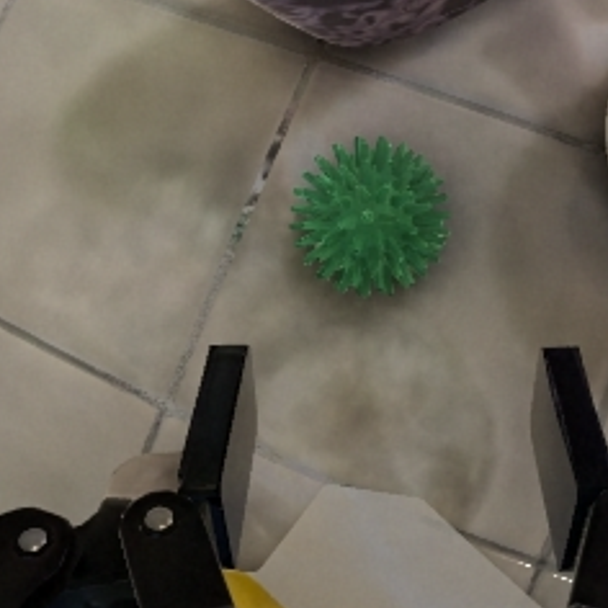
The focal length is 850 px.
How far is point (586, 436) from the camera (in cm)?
13.0
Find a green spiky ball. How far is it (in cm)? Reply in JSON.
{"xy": [398, 197], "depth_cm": 20.1}
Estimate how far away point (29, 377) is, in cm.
23.7
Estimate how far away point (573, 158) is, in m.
0.232
